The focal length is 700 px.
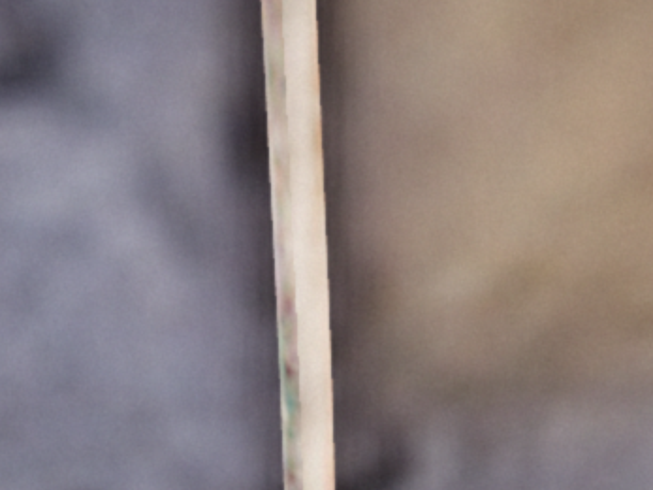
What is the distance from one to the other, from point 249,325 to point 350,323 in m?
0.011

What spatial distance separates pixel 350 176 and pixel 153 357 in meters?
0.030

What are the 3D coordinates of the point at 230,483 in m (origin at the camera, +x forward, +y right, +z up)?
(0.087, -0.012, -0.029)

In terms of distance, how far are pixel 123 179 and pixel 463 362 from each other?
0.142 feet

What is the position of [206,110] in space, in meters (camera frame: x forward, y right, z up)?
(0.069, -0.012, 0.013)

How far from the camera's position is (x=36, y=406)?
0.264 feet

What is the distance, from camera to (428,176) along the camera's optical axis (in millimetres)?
73

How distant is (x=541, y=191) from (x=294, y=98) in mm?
30

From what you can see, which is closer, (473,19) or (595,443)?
(473,19)

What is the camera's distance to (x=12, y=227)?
0.072 meters

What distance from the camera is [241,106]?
0.227 feet

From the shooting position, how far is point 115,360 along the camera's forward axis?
7.9cm

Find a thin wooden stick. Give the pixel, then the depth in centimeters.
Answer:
(288,46), 6.0 centimeters

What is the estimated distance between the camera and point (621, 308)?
8.1 cm

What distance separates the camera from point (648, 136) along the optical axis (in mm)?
74

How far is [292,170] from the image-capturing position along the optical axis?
6.4 centimetres

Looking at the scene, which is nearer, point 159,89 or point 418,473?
point 159,89
